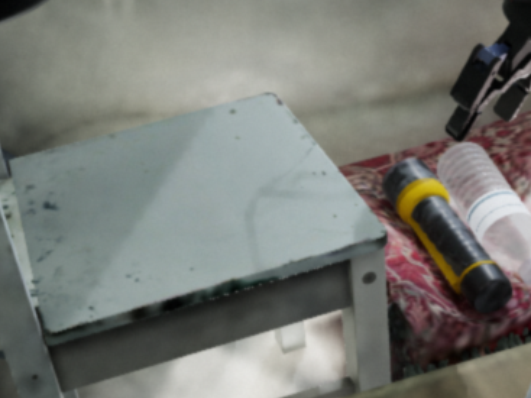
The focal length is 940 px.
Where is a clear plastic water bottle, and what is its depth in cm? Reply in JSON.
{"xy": [501, 209], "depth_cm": 101.6}
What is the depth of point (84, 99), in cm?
119.5
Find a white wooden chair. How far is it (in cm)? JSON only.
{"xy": [78, 243], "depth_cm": 74.4}
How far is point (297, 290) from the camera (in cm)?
70.5
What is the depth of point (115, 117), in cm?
121.8
